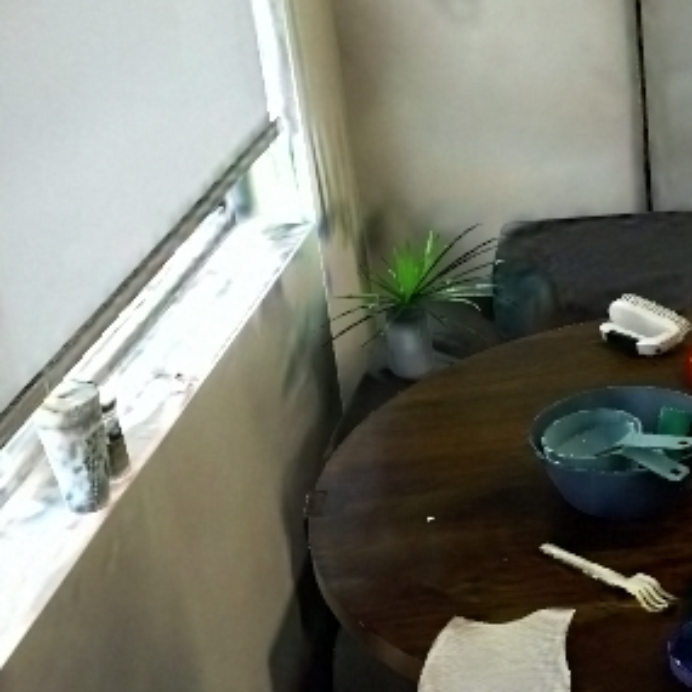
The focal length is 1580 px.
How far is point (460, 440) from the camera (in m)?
1.60
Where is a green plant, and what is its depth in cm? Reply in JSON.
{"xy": [411, 312], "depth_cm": 274.7}
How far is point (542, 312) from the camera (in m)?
2.97
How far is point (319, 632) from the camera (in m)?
2.83
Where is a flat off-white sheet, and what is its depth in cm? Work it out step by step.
Pixel: (515, 668)
Endpoints: (420, 676), (567, 663)
Size in pixels = √((567 - 420)² + (676 - 663)²) = 148 px
True size ≈ 11.6 cm
Distance from the camera = focal length · true size / size in pixels = 1580 · 11.6 / 148 = 123.8 cm
